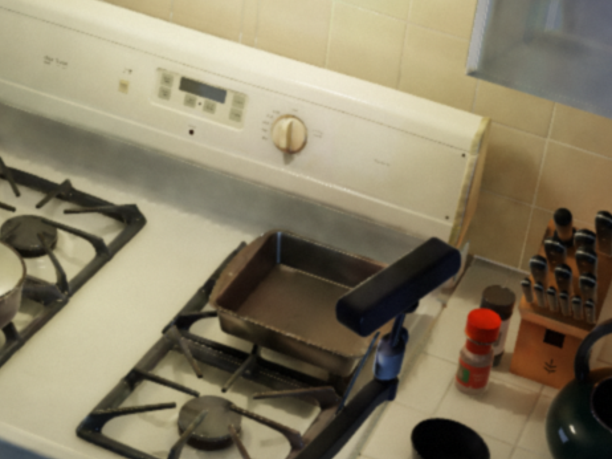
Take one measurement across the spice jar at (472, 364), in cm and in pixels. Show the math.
Actual size ~ 4.3 cm
Edge pixels: (458, 361), (491, 368)
Size in pixels = sqrt((491 - 458)**2 + (368 - 361)**2) = 34 px
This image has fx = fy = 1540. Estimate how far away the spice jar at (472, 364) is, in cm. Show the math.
Depth = focal length * actual size / size in pixels = 1540 * 4.3 / 34 = 194.8 cm
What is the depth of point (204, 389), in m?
1.996
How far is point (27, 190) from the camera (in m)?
2.274
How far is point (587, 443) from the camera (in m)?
1.833
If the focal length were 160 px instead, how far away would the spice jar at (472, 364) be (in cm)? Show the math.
Depth = focal length * actual size / size in pixels = 160 * 4.3 / 34 = 20.2 cm
